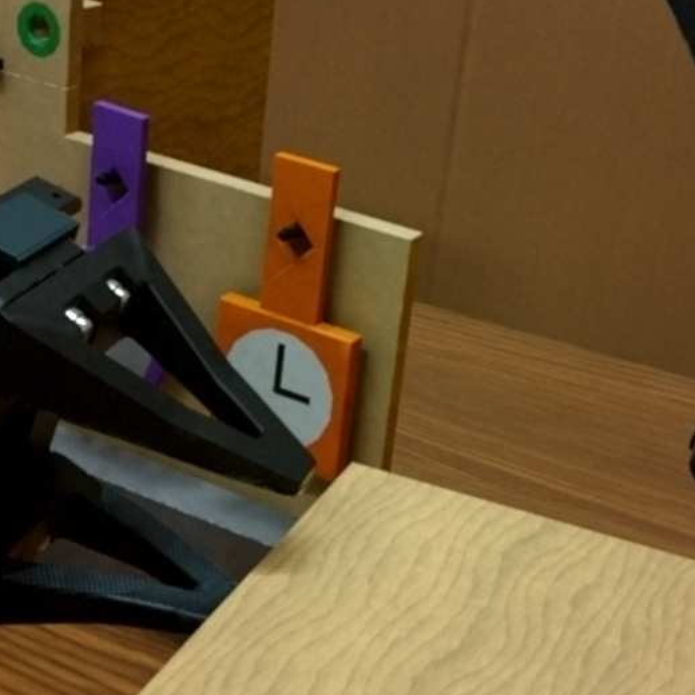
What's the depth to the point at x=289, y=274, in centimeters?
54.2cm
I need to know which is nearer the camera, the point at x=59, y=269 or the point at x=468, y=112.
the point at x=59, y=269
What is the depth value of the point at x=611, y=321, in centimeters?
87.7cm
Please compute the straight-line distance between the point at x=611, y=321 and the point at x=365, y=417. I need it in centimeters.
34.8cm
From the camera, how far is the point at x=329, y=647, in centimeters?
38.5cm
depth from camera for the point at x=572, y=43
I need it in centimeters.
83.8cm
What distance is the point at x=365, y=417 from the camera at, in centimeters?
55.7cm
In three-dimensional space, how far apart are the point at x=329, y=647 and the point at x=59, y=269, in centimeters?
12.0cm
